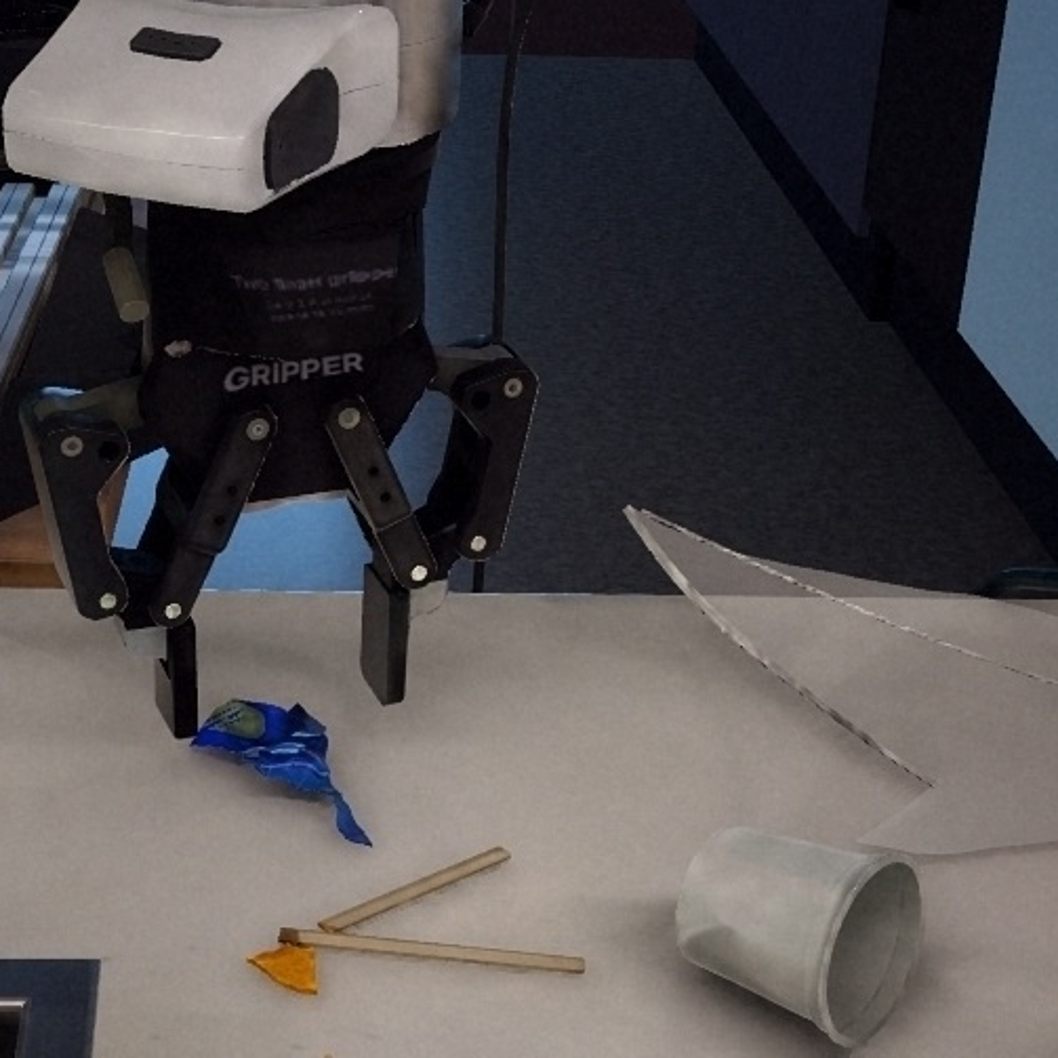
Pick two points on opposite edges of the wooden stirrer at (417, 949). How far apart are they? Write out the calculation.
Actual size ≈ 7.8 cm
Edge pixels: (279, 935), (584, 966)
Apparent size = √((584 - 279)² + (966 - 935)²) = 307 px
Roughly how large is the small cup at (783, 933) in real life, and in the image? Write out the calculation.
Actual size ≈ 6.2 cm
Edge pixels: (675, 914), (918, 958)
Apparent size = √((918 - 675)² + (958 - 914)²) = 247 px
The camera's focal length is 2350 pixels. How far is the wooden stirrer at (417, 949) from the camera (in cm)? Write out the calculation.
Depth = focal length · actual size / apparent size = 2350 · 7.8 / 307 = 59.7 cm
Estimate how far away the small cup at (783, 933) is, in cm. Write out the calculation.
Depth = focal length · actual size / apparent size = 2350 · 6.2 / 247 = 59.0 cm
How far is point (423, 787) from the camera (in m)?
0.674
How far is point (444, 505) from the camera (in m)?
0.667
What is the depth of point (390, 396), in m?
0.631
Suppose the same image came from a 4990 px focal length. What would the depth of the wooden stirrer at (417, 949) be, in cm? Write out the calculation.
Depth = focal length · actual size / apparent size = 4990 · 7.8 / 307 = 126.8 cm
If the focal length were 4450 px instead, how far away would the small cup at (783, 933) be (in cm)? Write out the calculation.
Depth = focal length · actual size / apparent size = 4450 · 6.2 / 247 = 111.7 cm
